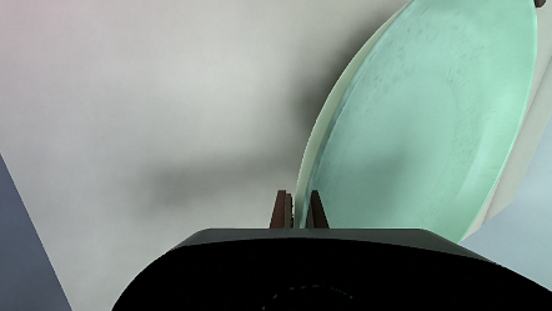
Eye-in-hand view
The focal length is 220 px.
Operator: What's the depth of the point at x=133, y=116 in this frame? A rough figure will do. Say it as you would aloud.
Robot: Ten centimetres
Operator: Of the point at x=437, y=219 and the point at x=294, y=180, which lies nearer to the camera?
Robot: The point at x=294, y=180
Operator: the point at x=172, y=95 vs the point at x=179, y=220, which is further away
Robot: The point at x=179, y=220
Operator: Tell me the distance between the point at x=503, y=26 and the point at x=133, y=116. A rough figure will do. Say it as you would aloud.
Robot: Nineteen centimetres
Operator: Would you say the point at x=503, y=26 sits under 20 centimetres away from the camera? Write 1 for yes and 0 for no.
Robot: 1
Operator: What depth does the camera see the point at x=150, y=93 at? A rough figure will do. Say it as you would aloud.
Robot: Ten centimetres
Operator: Distance of the point at x=150, y=93 relative to the point at x=294, y=180? A rough figure will do. Say it as you would aloud.
Robot: Ten centimetres
